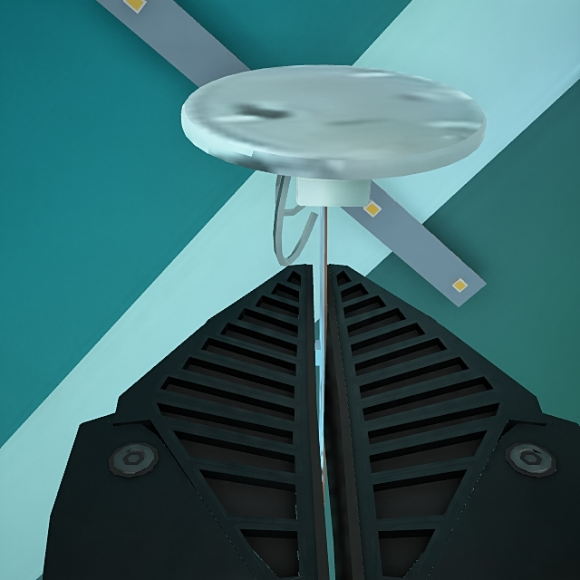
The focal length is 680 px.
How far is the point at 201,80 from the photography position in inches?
5.46

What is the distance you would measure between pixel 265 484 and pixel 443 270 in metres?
0.109

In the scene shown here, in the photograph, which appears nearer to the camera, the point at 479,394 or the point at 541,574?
the point at 541,574

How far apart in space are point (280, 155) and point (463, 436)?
0.131 feet

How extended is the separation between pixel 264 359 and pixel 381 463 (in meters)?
0.024

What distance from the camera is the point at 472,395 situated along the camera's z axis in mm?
87

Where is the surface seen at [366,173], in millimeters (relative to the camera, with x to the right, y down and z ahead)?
(9, -13, 77)

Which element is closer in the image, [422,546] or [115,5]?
[422,546]

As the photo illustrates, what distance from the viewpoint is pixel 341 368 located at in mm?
92

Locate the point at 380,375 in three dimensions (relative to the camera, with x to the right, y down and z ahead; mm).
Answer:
(12, 12, 91)

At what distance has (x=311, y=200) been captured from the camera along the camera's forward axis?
9.1cm

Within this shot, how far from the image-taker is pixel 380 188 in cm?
15.7

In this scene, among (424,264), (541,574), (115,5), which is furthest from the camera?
(424,264)

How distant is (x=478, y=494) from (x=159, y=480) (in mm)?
35

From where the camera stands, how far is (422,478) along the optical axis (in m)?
0.076

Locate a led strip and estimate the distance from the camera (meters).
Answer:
[308, 117], 0.089 meters

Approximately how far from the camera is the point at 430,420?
3.30 inches

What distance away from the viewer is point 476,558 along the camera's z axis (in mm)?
66
